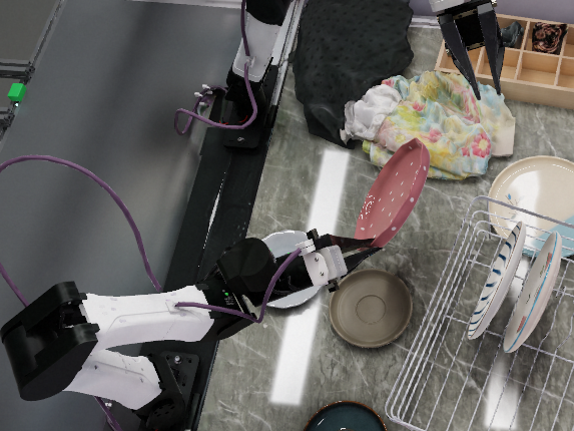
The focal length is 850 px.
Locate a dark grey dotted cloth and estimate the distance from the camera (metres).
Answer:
[350,27], 1.673 metres

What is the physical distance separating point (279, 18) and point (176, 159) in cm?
44.5

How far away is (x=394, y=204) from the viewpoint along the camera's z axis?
1.293 m

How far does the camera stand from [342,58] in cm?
166.8

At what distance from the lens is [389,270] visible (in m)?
1.483

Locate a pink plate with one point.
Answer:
(412, 169)

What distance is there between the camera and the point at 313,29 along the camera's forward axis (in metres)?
1.699

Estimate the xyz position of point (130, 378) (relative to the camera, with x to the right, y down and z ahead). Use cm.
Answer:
(-21.7, 22.7, 122.3)

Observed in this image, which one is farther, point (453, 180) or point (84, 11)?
point (84, 11)

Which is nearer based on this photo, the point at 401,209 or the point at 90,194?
the point at 401,209

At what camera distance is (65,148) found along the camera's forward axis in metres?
1.736

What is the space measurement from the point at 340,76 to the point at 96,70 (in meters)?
0.530

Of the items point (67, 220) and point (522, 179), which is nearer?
point (522, 179)

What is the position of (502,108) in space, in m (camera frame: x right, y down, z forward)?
(0.406, -0.201, 1.565)

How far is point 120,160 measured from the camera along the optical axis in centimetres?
169.7

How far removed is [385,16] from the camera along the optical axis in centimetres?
168.3

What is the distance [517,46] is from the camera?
5.294ft

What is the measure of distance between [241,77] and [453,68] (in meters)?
0.428

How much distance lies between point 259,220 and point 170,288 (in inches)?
7.89
